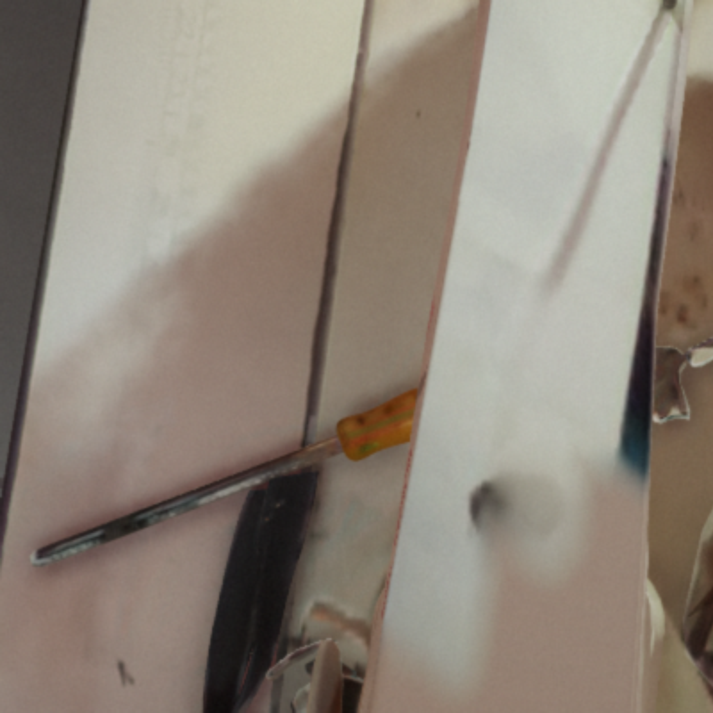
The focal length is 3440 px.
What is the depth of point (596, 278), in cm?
115.3
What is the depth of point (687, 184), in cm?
139.1
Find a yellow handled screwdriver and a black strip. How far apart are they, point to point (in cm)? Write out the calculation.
Yellow handled screwdriver: at (362, 428), depth ~ 134.1 cm
Black strip: at (261, 524), depth ~ 133.8 cm
Difference across the image ~ 5.4 cm
Depth difference = 134.1 - 133.8 = 0.3 cm
Distance = sqrt(difference across the image**2 + depth difference**2) = sqrt(5.4**2 + 0.3**2) = 5.4 cm
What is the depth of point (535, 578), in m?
1.123
